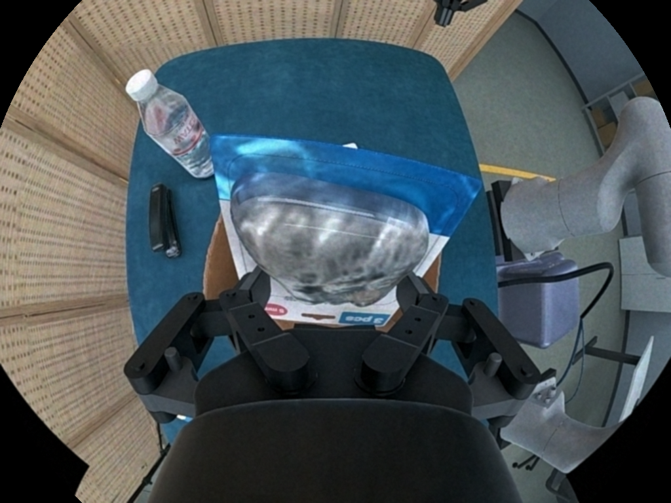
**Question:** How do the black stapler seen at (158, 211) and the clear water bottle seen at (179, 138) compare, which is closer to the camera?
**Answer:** clear water bottle

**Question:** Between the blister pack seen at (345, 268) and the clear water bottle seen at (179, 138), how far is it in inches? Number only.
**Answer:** 10.5

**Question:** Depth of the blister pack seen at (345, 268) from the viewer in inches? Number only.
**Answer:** 4.5

